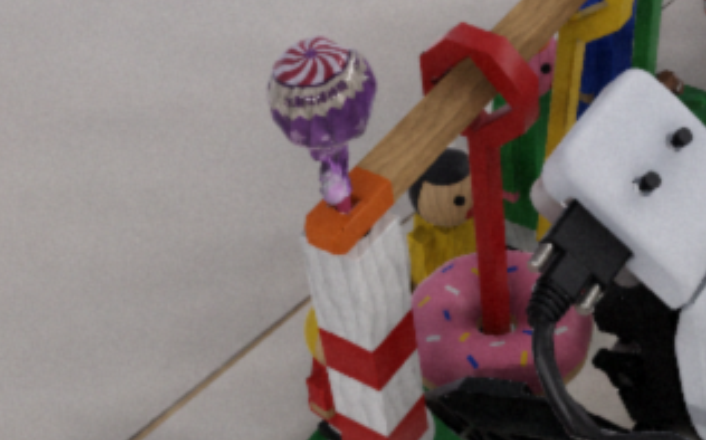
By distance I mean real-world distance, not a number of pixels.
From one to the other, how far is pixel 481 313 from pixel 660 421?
0.309 feet

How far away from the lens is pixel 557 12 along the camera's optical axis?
429 mm

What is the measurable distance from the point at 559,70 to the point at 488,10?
32.1cm

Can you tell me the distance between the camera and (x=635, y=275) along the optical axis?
0.392m

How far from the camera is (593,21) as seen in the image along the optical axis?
448 mm

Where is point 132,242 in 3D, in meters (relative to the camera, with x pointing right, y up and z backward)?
(-0.104, -0.011, -0.687)

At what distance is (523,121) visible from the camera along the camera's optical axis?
409 millimetres

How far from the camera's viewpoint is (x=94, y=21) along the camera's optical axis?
81.8 cm

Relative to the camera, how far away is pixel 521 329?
47.6cm

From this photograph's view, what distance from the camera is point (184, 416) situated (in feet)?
1.997

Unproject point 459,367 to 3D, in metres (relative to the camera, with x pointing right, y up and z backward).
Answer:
(0.035, -0.049, -0.468)

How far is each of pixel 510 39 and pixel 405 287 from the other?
0.266 feet

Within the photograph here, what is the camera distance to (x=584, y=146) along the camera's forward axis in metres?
0.379

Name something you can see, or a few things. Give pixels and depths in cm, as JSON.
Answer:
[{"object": "red hanger", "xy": [459, 48], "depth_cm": 40.5}, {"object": "bar", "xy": [409, 146], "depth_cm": 39.1}, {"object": "purple lollipop", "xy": [334, 81], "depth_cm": 33.6}, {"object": "yellow hanger", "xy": [568, 65], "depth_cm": 46.8}]

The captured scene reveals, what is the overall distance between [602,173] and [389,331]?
3.01 inches
